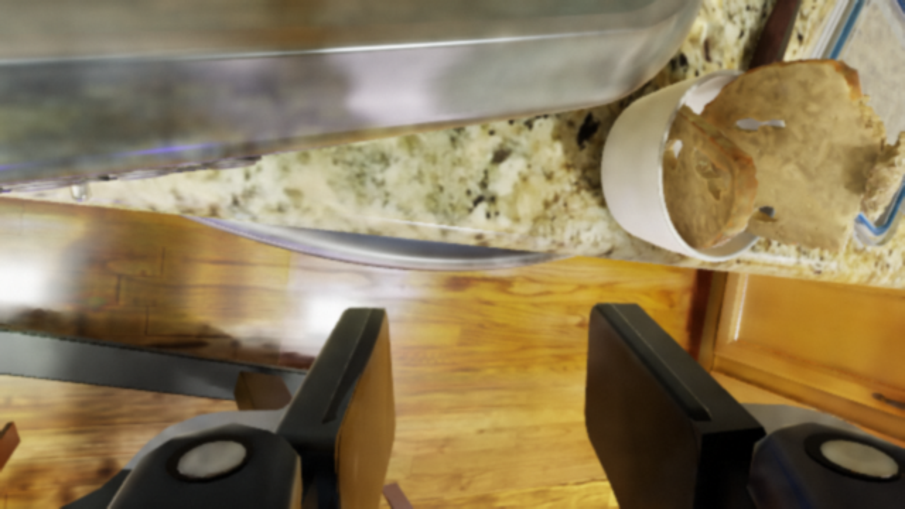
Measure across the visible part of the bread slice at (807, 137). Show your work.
Physical size ≈ 10.1 cm
Edges: (780, 62), (846, 245)
Apparent size = √((846 − 780)² + (245 − 62)²) = 195 px
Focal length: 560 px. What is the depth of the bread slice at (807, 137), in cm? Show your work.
Depth = focal length × physical size ÷ apparent size = 560 × 10.1 ÷ 195 = 29.0 cm
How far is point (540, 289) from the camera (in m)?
1.47
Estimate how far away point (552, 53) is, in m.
0.09
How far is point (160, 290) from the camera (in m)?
1.07
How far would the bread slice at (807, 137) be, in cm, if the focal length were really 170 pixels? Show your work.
Depth = focal length × physical size ÷ apparent size = 170 × 10.1 ÷ 195 = 8.8 cm
